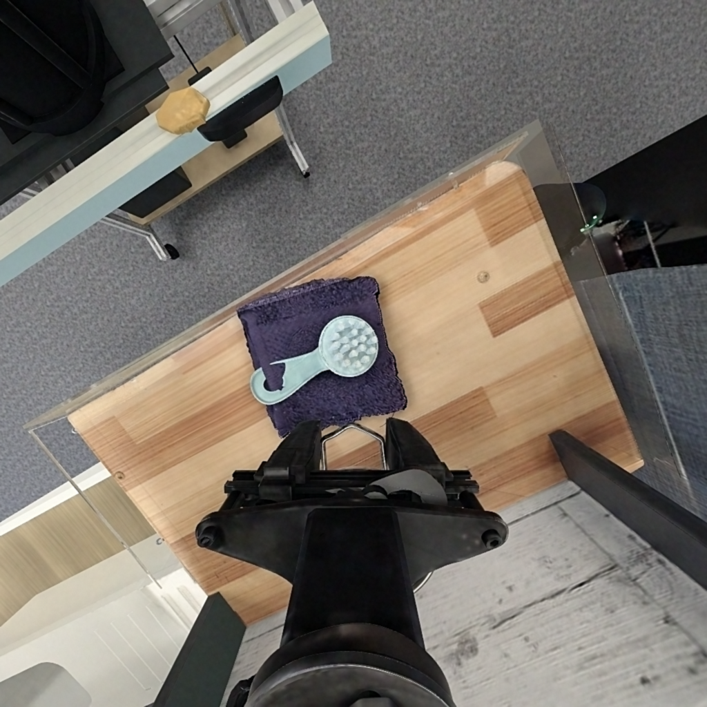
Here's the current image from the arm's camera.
* **depth of the point at (x=454, y=140):** 27.8 inches
* **real distance the silver metal pan located at (x=331, y=436) to the pale teal brush located at (x=351, y=353):** 2.1 inches
* **the point at (x=91, y=107) to the point at (x=14, y=7) straight line:** 1.7 inches
